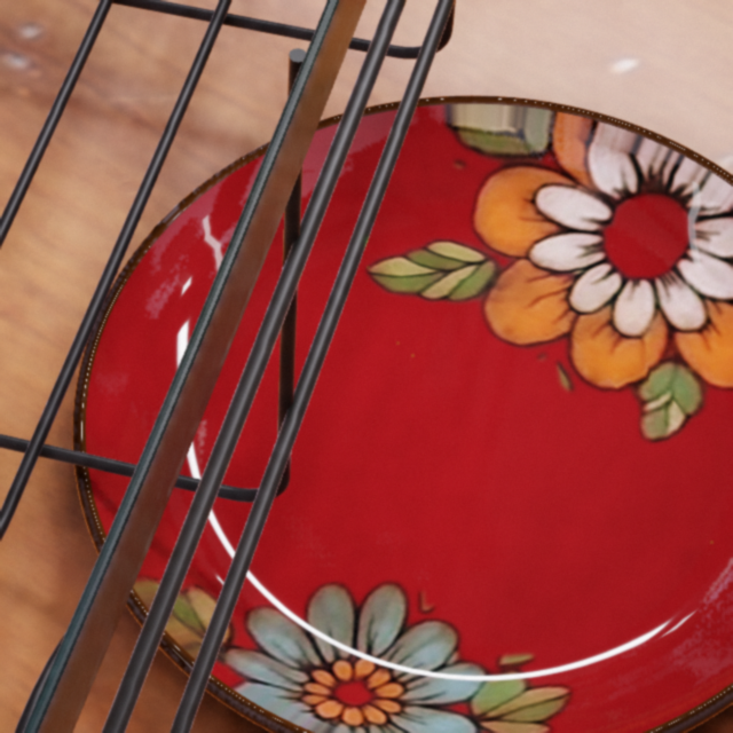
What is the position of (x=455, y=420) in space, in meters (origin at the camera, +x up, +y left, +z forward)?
(-0.011, -0.018, 0.503)

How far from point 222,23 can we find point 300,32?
0.017 metres

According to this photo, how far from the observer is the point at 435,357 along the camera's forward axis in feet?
1.678

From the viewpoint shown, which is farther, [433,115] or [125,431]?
[433,115]

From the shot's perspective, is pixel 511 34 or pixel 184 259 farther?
pixel 511 34

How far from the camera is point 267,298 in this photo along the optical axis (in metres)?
0.520

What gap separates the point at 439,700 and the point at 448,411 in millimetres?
66

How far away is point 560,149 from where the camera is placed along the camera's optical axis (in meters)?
0.532

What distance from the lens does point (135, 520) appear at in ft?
1.056

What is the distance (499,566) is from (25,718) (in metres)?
0.105

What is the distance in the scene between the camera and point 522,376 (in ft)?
1.668

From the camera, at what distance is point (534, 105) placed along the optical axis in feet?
1.746

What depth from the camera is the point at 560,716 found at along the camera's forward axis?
0.460m

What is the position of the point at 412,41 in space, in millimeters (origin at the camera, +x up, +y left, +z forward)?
(75, -11, 570)

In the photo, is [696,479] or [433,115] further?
[433,115]

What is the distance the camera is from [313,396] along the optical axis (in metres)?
0.507

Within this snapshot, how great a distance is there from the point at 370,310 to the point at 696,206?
7.3 centimetres
